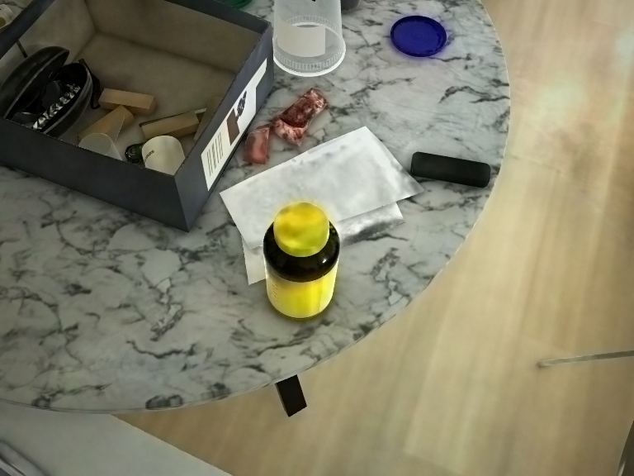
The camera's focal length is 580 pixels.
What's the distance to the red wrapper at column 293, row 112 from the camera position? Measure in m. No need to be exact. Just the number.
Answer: 0.8
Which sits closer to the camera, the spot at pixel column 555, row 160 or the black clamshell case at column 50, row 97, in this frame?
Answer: black clamshell case at column 50, row 97
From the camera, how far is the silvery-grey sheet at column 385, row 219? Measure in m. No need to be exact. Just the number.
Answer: 0.7
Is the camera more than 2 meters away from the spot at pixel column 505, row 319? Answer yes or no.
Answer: No.
